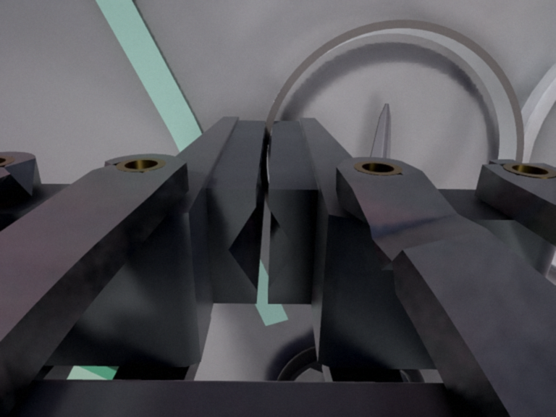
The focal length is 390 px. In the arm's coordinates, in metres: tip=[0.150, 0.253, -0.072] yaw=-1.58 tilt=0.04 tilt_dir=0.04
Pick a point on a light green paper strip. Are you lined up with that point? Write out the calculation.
Light green paper strip: at (137, 36)
Where the gripper would land: (269, 147)
Error right in the picture ≈ -0.037 m
Error up in the picture ≈ 0.033 m
Picture right, in the arm's axes = (cos(yaw), sin(yaw)) = (cos(-1.58), sin(-1.58)) = (-0.009, -1.000)
Picture up, in the arm's axes = (-sin(yaw), cos(yaw)) = (1.000, -0.009)
Move = error right × picture right + error up × picture up = -0.037 × (-0.009, -1.000) + 0.033 × (1.000, -0.009) = (0.033, 0.037) m
Target = tip + move = (0.150, 0.253) + (0.033, 0.037) = (0.183, 0.290) m
Length of the move = √(0.033² + 0.037²) = 0.050 m
Lined up (within 0.02 m)? 0.050 ≥ 0.02, so no
